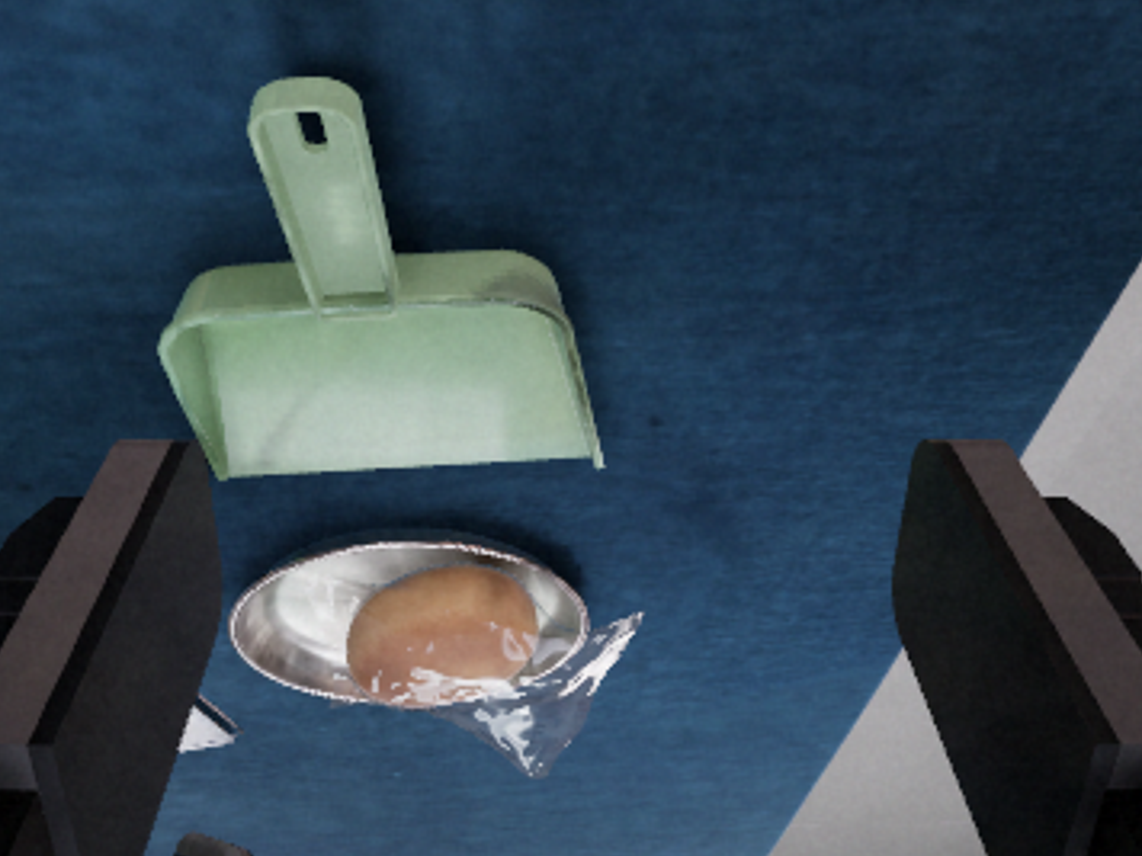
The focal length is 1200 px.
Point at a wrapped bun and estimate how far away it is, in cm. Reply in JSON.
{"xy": [444, 629], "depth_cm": 42.1}
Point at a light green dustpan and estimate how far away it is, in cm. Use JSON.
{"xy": [489, 322], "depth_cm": 35.0}
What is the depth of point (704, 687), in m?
0.555
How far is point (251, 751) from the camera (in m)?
0.594
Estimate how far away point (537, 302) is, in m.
0.312
